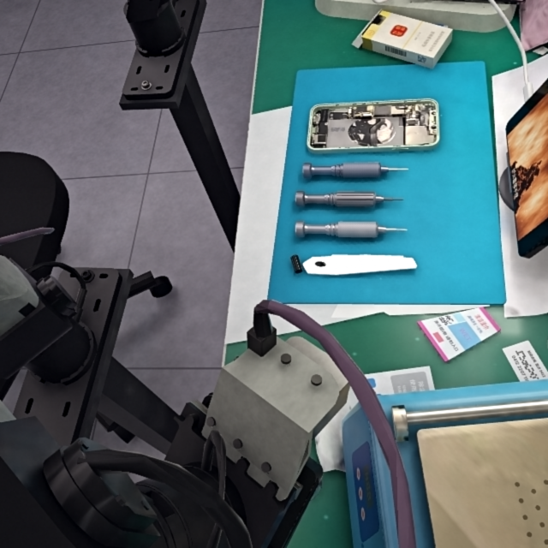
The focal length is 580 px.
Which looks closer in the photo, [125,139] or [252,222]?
[252,222]

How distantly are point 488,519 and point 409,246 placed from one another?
11.29 inches

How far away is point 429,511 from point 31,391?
1.289 feet

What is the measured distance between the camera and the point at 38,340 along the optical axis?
47.1 cm

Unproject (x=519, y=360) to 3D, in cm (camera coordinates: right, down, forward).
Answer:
(21.7, 7.6, 51.4)

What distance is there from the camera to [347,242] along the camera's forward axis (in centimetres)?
60.2

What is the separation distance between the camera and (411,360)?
0.531m

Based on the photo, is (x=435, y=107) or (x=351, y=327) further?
(x=435, y=107)

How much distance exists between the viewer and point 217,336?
140.8 cm

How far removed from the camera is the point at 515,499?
1.207 ft

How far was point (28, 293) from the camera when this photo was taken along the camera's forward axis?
44.0 cm

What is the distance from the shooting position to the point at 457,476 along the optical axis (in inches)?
14.98

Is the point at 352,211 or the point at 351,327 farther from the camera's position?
the point at 352,211

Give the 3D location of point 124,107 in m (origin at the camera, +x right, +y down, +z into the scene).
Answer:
(-0.199, -0.222, 0.775)

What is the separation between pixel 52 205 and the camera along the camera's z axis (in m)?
1.058

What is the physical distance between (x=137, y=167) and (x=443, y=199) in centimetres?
128.4

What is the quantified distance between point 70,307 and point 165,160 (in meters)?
1.276
